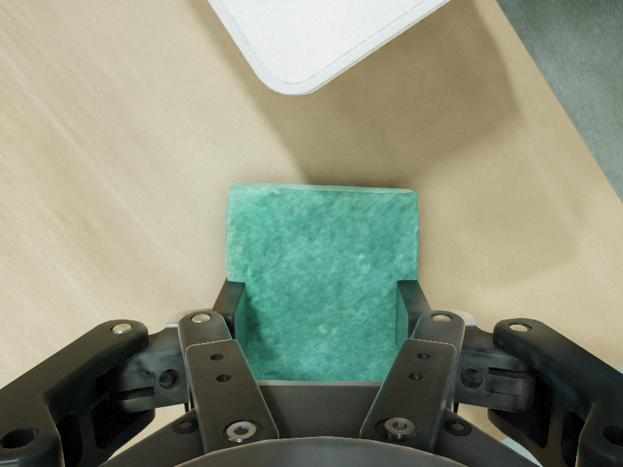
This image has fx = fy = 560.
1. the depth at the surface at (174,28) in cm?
About 18.4 cm
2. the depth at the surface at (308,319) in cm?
About 18.0 cm
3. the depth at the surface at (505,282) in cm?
About 20.3 cm
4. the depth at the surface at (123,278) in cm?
About 20.6 cm
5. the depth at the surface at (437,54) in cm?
About 18.4 cm
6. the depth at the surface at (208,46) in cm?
About 18.5 cm
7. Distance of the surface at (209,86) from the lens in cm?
About 18.8 cm
